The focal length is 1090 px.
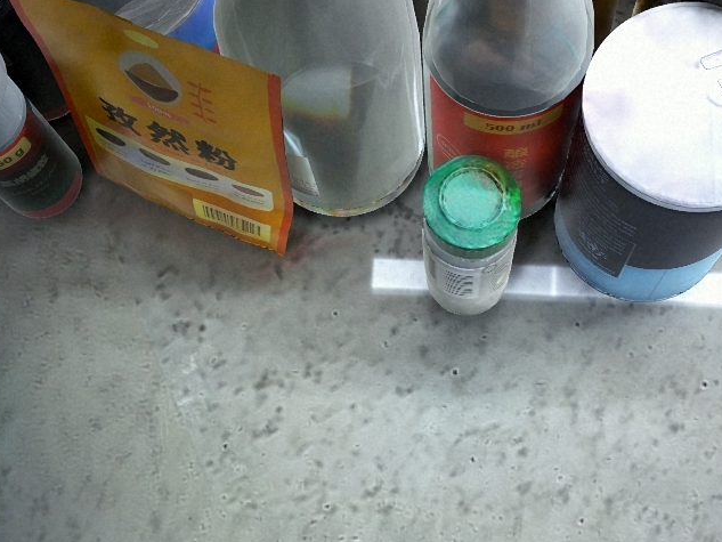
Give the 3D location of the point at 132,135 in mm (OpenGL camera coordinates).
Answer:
(-103, 61, -497)

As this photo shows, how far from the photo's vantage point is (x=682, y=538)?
1.655 ft

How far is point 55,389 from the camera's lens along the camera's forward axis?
549 mm

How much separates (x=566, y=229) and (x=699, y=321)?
82 millimetres

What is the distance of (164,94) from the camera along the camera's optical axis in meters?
0.448

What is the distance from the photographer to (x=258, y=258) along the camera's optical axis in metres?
0.560

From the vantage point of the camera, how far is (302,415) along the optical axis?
0.535 meters

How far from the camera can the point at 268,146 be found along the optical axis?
0.455 meters

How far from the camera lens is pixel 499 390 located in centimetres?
53.1

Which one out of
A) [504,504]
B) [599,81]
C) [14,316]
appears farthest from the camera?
[14,316]

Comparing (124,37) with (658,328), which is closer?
(124,37)

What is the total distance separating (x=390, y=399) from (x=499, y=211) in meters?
0.138

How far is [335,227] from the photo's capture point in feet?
1.842

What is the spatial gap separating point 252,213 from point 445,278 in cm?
10.3

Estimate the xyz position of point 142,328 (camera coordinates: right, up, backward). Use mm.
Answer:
(-110, -29, -555)

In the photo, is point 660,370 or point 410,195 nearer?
point 660,370

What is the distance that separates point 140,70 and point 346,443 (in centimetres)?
20.3
